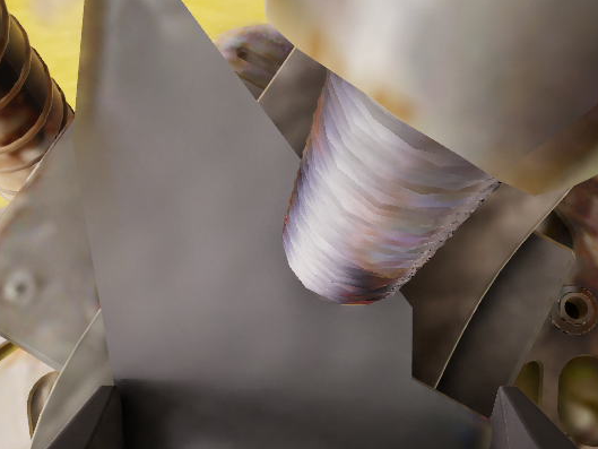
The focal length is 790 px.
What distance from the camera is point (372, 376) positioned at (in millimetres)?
135

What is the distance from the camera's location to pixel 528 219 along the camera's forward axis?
16.6 centimetres

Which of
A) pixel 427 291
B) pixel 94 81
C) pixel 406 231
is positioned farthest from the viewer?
pixel 427 291

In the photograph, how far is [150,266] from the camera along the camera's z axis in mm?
132

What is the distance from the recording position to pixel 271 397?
13.5 cm

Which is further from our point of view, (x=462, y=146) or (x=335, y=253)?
(x=335, y=253)

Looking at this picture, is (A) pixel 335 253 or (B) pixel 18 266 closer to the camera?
(A) pixel 335 253

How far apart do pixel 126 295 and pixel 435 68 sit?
0.336 feet

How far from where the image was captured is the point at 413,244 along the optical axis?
0.082m

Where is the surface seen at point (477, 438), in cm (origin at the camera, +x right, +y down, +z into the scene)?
(3.1, 3.7, 13.7)

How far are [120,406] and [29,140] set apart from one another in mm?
71

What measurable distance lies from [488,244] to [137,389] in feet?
0.256

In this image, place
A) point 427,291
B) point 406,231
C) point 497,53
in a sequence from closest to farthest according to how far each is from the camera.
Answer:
point 497,53 < point 406,231 < point 427,291

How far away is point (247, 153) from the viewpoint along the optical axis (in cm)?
13.0

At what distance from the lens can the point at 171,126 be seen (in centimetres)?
12.9

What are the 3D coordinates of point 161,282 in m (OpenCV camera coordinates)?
(-0.023, 0.010, 0.132)

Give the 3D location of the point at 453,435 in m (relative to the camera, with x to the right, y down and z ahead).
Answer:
(0.027, 0.037, 0.137)

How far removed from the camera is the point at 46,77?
175 mm

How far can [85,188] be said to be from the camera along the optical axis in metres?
0.130

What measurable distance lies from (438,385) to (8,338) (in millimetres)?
92

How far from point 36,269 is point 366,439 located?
0.269ft

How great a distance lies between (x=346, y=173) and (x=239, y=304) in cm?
6.5

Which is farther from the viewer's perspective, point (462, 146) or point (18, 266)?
point (18, 266)
